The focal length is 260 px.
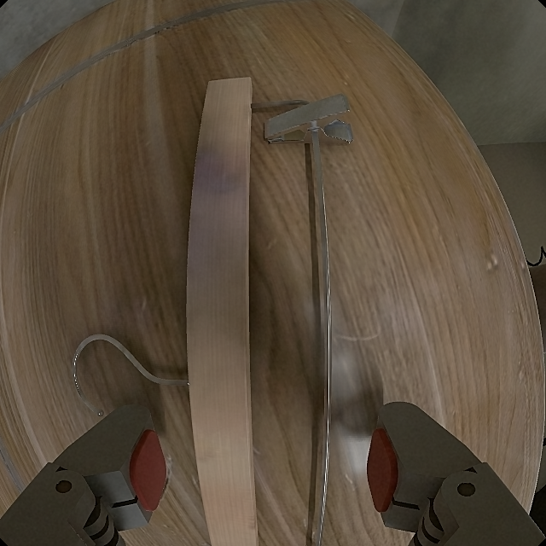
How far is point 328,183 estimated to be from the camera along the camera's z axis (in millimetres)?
134

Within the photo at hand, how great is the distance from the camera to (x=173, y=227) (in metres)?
0.13

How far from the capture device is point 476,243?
5.04 inches

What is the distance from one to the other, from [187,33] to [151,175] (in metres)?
0.17

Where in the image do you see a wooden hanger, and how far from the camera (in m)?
(221,415), 0.106 m

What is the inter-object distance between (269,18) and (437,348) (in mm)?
297

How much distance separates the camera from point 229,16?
0.17m

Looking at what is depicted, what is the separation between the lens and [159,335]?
124 millimetres

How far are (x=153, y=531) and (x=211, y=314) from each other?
16.9 centimetres

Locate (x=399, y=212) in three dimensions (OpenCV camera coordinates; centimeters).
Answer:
(7.0, -3.4, 13.1)

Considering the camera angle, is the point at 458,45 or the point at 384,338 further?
the point at 458,45

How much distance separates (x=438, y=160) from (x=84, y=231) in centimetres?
23.1

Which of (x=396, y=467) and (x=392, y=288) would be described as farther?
(x=392, y=288)

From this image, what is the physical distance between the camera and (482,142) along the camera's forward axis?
1.05m

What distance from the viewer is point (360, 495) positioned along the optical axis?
0.11m

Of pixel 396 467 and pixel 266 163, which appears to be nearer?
pixel 396 467

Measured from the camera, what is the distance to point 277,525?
4.17 inches

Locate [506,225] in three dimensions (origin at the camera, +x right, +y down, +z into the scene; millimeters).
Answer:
(162, -33, 129)
